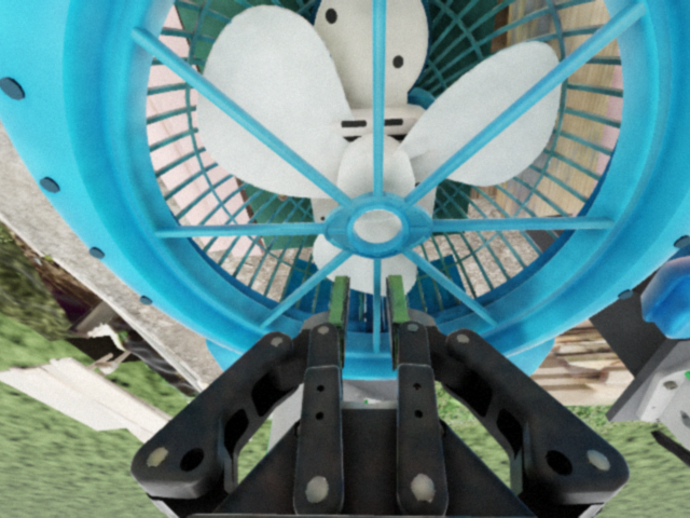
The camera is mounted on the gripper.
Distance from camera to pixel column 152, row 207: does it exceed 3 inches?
yes
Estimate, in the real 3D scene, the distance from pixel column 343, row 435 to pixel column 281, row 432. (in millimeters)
357 millimeters
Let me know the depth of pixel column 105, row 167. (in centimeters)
11.2 centimeters
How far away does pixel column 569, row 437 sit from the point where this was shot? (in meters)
0.076 meters
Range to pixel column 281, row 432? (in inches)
15.2 inches
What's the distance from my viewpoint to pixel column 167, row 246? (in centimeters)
14.5 centimeters
